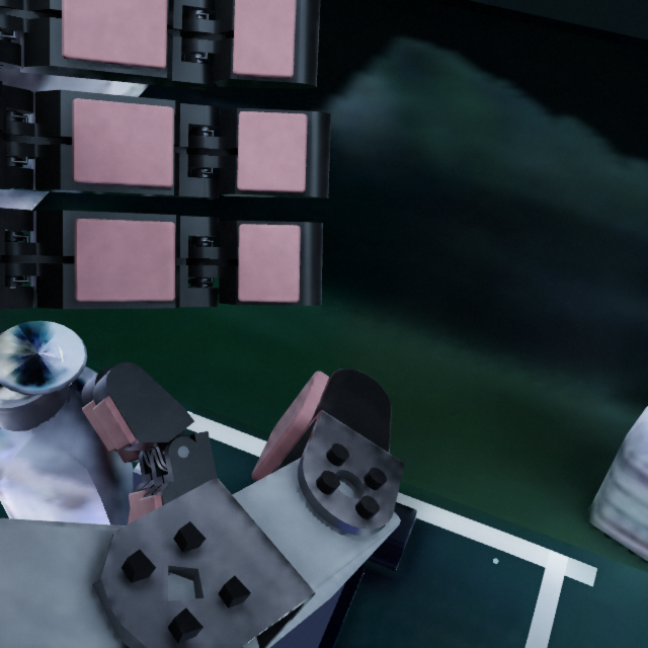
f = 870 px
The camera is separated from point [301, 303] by 26.9 cm.
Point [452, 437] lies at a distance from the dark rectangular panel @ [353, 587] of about 11.9 cm.
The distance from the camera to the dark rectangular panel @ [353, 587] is 44.0 cm.
